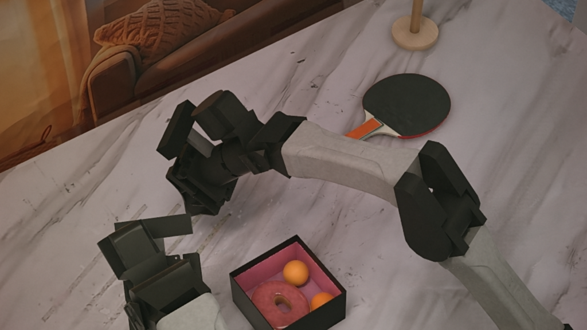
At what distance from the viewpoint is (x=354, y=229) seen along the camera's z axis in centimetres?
155.1

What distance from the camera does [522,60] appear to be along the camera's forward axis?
1792 millimetres

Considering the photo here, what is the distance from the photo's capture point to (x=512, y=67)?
178.1 cm

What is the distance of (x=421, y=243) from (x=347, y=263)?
13.25 inches

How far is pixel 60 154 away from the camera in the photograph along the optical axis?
166.4 cm

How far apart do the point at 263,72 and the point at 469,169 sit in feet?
1.421

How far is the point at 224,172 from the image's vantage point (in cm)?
136.1

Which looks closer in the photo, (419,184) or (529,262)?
(419,184)

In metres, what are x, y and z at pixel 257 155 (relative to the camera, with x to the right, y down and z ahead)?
(-0.049, -0.013, 1.271)

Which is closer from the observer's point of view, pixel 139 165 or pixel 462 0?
pixel 139 165

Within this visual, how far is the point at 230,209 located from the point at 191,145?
0.213 m

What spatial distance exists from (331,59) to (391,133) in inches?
8.80

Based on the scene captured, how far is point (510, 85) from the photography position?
1.751 metres

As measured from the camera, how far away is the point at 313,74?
5.833ft

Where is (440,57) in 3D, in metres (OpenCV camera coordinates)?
(0.279, -0.204, 1.801)

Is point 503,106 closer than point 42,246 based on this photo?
No

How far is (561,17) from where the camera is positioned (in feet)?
6.121
